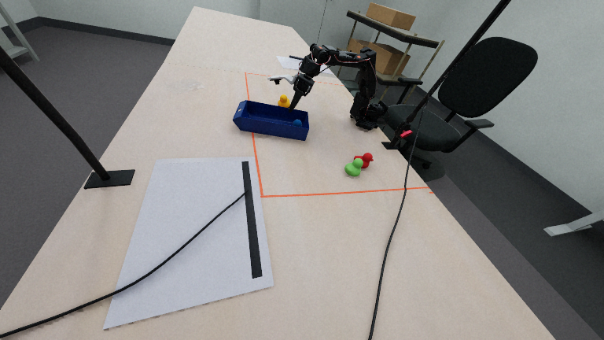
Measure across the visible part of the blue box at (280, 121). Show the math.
Real span ~ 21.8 cm
Endpoints: (235, 113), (309, 127)
Apparent span = sqrt((309 - 235)**2 + (127 - 113)**2) = 75 px
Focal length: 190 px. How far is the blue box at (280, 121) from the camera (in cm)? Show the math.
Depth = focal length * real span / apparent span = 190 * 21.8 / 75 = 55.2 cm
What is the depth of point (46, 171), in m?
1.099
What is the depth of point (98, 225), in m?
0.308
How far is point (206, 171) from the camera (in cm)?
42.4
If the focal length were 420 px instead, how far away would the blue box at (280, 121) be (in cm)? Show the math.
Depth = focal length * real span / apparent span = 420 * 21.8 / 75 = 122.1 cm
